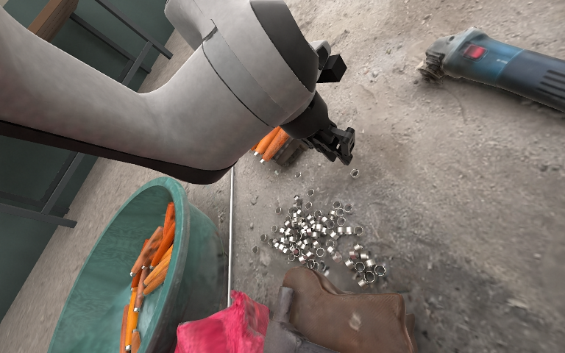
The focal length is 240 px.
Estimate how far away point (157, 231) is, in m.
0.80
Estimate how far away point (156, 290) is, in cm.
75.0
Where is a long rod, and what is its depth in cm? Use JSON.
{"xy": [229, 297], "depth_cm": 55.5}
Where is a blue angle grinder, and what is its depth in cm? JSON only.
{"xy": [499, 58], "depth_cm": 36.0}
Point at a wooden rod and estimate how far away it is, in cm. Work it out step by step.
Location: (145, 254)
Opposite edges: (131, 274), (162, 226)
Apparent size = sqrt((162 - 131)**2 + (274 - 226)**2) = 57 px
Physical size ~ 17.9 cm
Depth = focal length * physical size / apparent size = 240 * 17.9 / 57 = 75.4 cm
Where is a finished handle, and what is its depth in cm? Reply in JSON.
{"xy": [132, 316], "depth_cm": 73.9}
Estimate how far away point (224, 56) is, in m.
0.17
